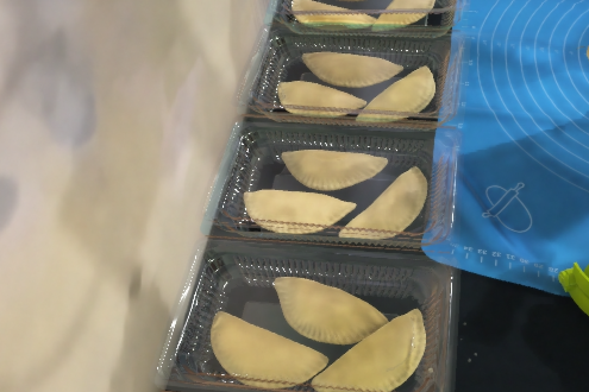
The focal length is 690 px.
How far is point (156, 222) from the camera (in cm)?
44.5
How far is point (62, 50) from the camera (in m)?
0.33
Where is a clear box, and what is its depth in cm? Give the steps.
Location: (376, 184)
Opposite edges: (232, 120), (461, 139)
Size in the image = sqrt((461 - 232)^2 + (139 - 120)^2) = 230 px
Real size ≈ 18.6 cm
Distance = focal length * real size / size in the image = 690 * 18.6 / 230 = 55.8 cm
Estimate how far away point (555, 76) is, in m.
0.60
